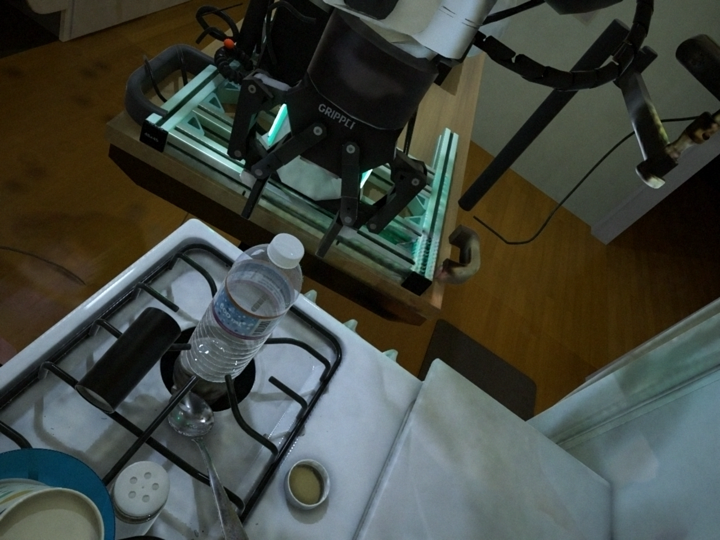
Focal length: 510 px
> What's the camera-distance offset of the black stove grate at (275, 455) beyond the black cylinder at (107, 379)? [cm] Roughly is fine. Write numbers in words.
Seven centimetres.
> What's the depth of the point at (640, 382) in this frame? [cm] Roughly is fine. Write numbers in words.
Seventy-three centimetres.
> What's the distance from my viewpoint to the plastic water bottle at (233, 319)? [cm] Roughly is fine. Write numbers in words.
Forty-five centimetres.
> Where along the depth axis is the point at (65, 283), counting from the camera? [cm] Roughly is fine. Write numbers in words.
One hundred forty-nine centimetres.
